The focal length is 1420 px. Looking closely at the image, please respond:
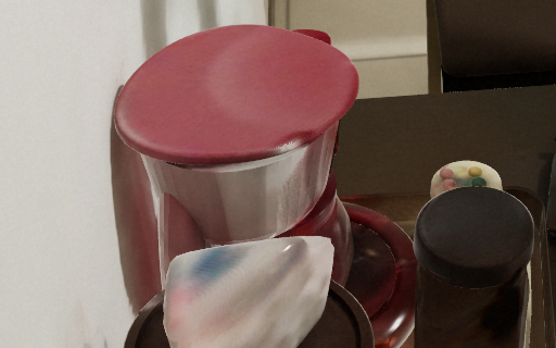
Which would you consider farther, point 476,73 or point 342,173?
point 476,73

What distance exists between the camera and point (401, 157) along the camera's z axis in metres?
1.361

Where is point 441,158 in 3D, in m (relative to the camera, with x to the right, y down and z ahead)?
(0.156, -0.015, 1.355)

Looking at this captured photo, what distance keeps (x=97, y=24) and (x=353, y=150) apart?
40.6 centimetres

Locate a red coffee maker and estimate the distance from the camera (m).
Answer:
[214,128], 1.039 m

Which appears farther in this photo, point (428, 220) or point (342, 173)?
point (342, 173)

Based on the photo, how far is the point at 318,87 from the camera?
106.5 cm

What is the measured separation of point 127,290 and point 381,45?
177.8cm

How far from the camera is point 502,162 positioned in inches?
52.83

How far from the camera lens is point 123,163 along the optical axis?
1.102 metres

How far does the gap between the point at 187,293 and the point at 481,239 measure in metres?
0.254

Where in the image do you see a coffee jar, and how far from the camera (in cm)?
(455,241), 101.7 cm

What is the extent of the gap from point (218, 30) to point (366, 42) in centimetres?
170.4

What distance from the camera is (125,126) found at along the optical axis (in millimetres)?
1050

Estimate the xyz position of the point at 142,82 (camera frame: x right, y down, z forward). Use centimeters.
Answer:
(-10.3, -7.0, 108.6)

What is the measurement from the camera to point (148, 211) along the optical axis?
120.4cm

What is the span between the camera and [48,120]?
86.1 centimetres

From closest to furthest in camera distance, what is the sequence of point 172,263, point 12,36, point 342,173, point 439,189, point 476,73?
point 12,36 < point 172,263 < point 439,189 < point 342,173 < point 476,73

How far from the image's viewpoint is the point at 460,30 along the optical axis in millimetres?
2052
